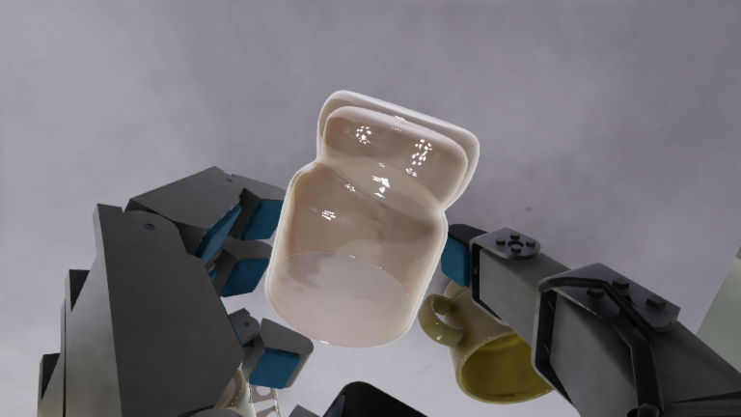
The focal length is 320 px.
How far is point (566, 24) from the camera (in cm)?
18.9
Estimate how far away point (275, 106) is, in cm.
20.8
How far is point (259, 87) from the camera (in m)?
0.202
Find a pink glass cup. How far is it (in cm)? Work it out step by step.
Position in the image: (376, 278)
Edges: (317, 340), (409, 109)
Size in the image = sqrt((409 - 317)**2 + (340 - 109)**2) = 249 px
True size ~ 9.6 cm
Distance = focal length * true size / size in the image = 320 * 9.6 / 249 = 12.3 cm
